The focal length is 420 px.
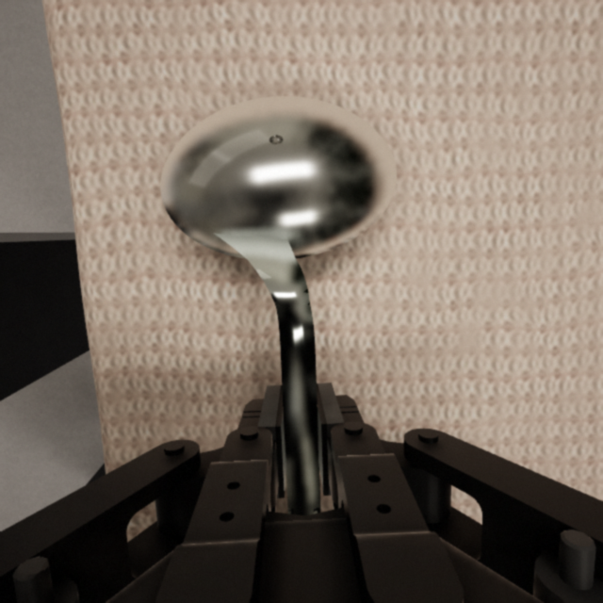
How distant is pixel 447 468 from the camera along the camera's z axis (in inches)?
3.69

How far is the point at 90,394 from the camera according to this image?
3.192 ft

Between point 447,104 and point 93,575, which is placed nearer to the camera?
point 93,575

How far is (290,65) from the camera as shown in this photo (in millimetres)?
165

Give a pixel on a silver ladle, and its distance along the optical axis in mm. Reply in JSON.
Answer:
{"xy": [275, 203], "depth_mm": 123}

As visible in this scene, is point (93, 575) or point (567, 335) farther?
point (567, 335)

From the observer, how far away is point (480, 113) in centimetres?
16.9

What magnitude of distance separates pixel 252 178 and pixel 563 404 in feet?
0.56

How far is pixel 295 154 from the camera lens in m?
0.12

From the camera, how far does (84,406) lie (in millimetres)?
978

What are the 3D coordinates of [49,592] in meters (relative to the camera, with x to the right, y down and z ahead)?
(-0.042, 0.048, 0.069)

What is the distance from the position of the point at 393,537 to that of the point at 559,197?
168mm

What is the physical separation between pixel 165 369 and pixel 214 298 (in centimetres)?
3.9

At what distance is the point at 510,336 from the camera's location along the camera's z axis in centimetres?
18.5

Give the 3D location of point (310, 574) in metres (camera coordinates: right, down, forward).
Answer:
(0.001, 0.043, 0.066)

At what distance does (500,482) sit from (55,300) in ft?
1.56

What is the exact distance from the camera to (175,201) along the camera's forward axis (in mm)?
132

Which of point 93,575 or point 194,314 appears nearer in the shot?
point 93,575
